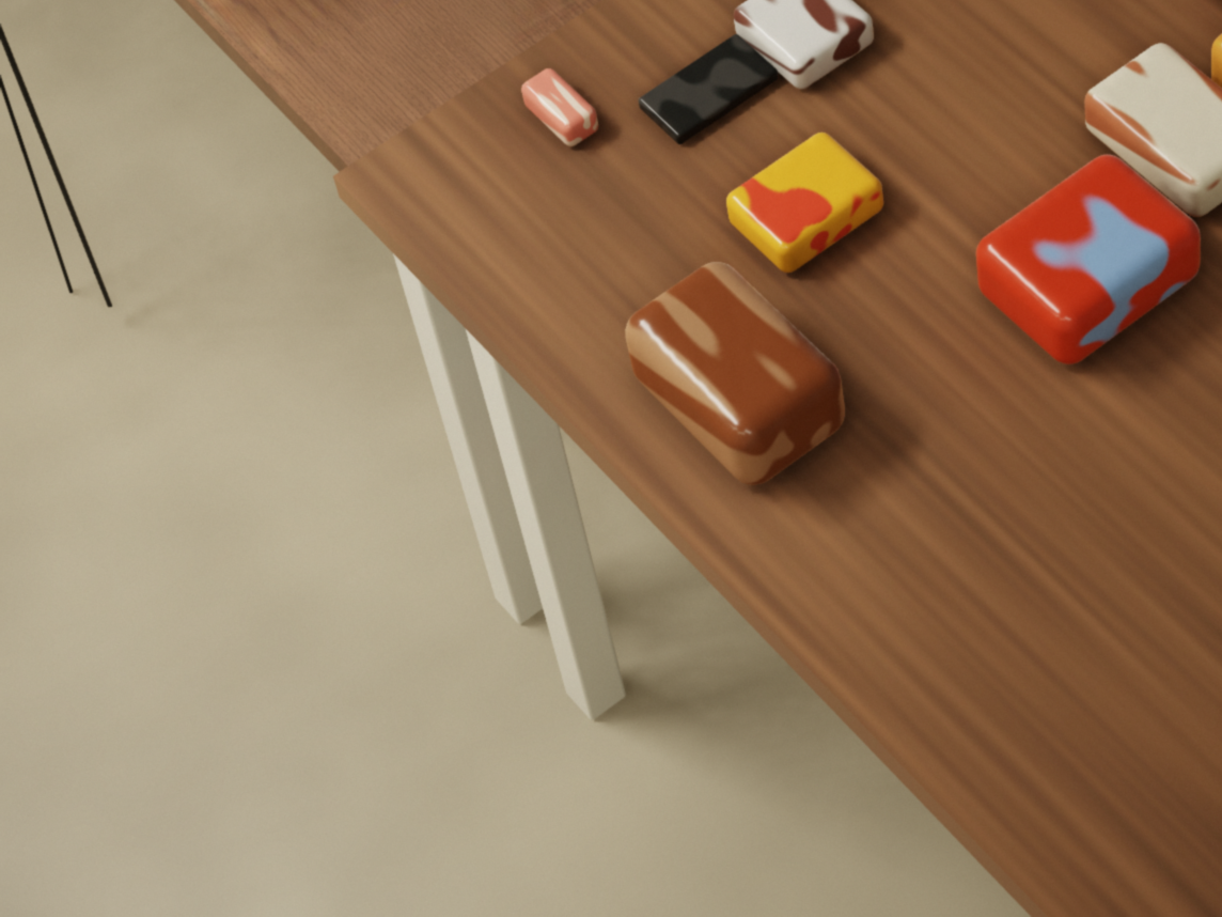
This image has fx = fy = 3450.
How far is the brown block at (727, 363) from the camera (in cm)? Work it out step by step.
Real span ≈ 14.5 cm
Opposite edges: (660, 296), (812, 448)
Span in the image = √((812 - 660)² + (448 - 296)²) = 215 px
Depth = focal length × real span / span in the image = 3450 × 14.5 / 215 = 232.7 cm
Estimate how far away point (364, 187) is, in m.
2.49
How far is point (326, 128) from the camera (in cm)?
253.0
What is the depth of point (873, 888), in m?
2.92
